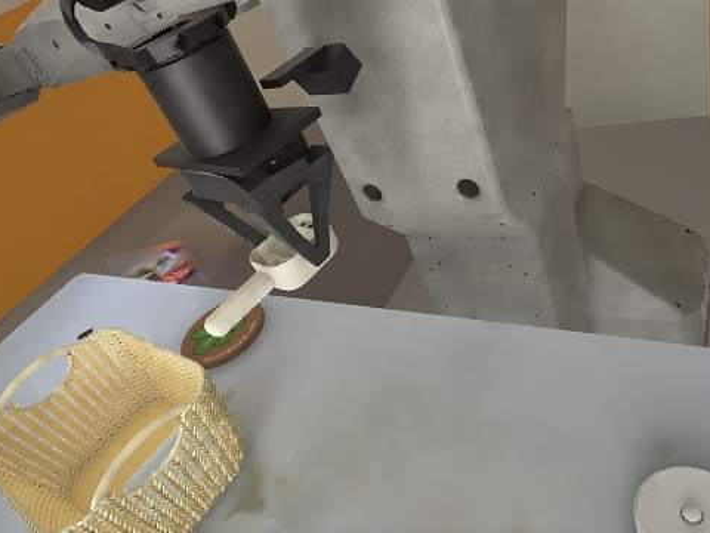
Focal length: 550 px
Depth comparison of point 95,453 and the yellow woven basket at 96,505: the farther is point 95,453.
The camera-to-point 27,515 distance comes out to 370 millimetres.
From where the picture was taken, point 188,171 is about 342 millimetres away.
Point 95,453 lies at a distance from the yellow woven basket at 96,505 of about 199 millimetres.
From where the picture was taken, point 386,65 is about 496 millimetres away.
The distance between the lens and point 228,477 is 434 millimetres.
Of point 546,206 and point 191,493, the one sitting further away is point 546,206.
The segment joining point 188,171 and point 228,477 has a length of 241 millimetres.
